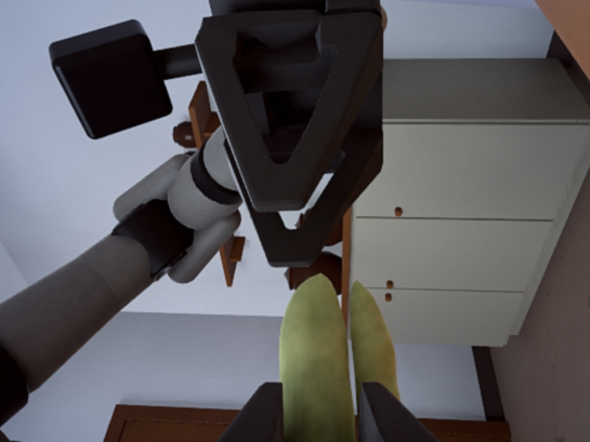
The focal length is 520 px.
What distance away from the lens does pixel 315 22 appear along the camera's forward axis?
17.9 cm

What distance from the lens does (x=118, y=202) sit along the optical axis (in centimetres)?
54.3

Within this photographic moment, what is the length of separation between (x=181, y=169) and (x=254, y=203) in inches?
14.75

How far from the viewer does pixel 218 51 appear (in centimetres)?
17.9

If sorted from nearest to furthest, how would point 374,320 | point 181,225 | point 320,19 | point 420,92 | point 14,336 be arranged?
point 374,320, point 320,19, point 14,336, point 181,225, point 420,92

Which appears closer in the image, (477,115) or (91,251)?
(91,251)

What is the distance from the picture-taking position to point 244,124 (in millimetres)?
166

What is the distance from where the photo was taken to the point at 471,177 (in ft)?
6.02

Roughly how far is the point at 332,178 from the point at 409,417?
138 millimetres

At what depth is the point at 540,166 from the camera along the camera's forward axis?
70.08 inches

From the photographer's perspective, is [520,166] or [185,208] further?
[520,166]

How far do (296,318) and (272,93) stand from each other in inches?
6.21

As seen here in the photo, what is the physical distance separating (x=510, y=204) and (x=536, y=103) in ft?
1.24

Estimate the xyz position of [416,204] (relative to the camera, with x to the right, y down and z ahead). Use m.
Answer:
(0.459, -0.061, 1.943)

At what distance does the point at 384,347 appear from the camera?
0.09 m

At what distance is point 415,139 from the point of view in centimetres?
174.6

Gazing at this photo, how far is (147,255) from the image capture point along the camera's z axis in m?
0.52

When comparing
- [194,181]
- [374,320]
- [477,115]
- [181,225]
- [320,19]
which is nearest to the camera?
[374,320]

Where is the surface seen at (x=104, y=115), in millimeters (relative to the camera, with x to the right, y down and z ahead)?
(-86, -48, 236)

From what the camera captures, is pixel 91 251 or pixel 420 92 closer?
pixel 91 251

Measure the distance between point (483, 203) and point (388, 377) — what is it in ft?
6.40

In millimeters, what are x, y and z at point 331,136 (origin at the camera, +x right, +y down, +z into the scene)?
(11, -26, 159)

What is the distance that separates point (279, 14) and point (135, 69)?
0.253 feet
